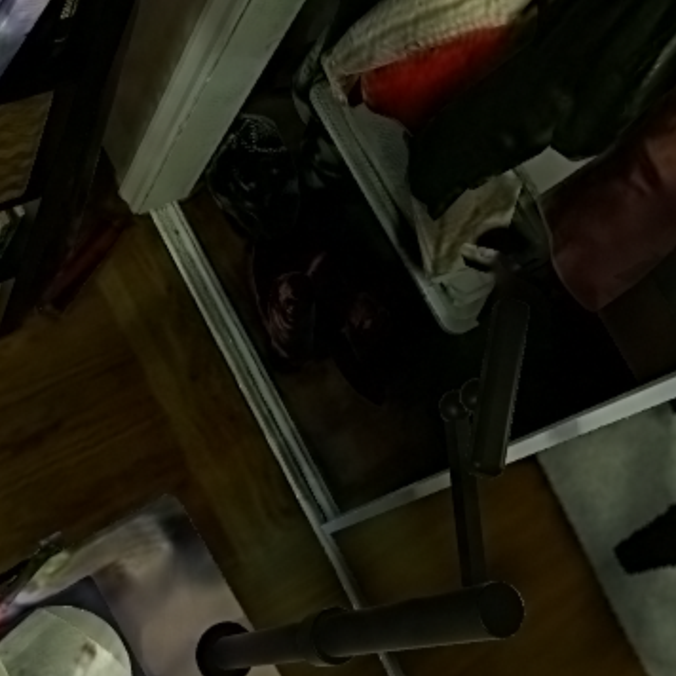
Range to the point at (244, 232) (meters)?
2.54 metres
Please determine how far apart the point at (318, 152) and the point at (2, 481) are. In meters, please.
0.94 metres
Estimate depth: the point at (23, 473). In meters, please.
2.23 metres
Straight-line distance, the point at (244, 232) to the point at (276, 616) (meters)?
0.85 metres
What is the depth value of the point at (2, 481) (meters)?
2.21 metres
